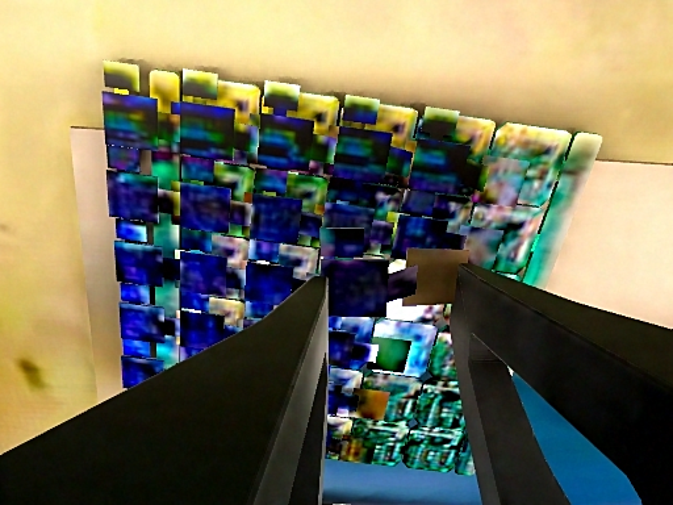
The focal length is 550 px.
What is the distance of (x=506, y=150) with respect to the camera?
0.412ft

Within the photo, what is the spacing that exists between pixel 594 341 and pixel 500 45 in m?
0.087

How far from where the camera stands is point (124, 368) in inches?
6.20

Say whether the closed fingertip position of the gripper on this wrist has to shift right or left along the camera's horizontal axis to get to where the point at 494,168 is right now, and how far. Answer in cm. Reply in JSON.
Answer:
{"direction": "right", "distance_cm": 2.6}

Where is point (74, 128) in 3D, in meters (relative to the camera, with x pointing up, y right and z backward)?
(0.029, -0.061, -0.127)

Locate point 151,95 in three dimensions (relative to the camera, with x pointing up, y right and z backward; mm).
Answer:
(35, -41, -121)

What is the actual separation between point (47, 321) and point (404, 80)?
119 mm

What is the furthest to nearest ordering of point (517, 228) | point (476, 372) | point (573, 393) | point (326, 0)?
point (517, 228) → point (326, 0) → point (476, 372) → point (573, 393)

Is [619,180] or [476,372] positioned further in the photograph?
[619,180]

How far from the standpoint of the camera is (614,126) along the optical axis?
0.127m

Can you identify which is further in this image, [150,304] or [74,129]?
[150,304]

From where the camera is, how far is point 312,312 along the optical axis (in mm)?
72

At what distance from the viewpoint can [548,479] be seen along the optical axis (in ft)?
0.256

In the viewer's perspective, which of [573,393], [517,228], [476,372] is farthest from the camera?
[517,228]

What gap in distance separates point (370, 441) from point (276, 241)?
7.4 centimetres

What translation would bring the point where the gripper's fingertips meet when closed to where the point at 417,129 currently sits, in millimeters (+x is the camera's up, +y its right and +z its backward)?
(37, 8, -21)

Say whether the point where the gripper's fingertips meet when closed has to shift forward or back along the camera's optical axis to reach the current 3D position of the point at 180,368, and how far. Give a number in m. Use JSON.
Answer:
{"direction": "back", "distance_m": 0.053}

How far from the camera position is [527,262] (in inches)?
5.56

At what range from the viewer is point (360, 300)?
101 mm

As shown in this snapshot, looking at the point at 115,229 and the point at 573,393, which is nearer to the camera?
the point at 573,393

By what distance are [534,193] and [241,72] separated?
0.074 m

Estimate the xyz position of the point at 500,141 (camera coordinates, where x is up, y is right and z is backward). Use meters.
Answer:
(0.025, 0.037, -0.125)

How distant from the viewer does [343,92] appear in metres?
0.124

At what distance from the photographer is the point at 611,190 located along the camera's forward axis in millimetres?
131

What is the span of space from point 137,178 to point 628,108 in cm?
11.4

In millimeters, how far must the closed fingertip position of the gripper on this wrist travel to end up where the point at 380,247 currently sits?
36

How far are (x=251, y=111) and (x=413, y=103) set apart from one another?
0.120 feet
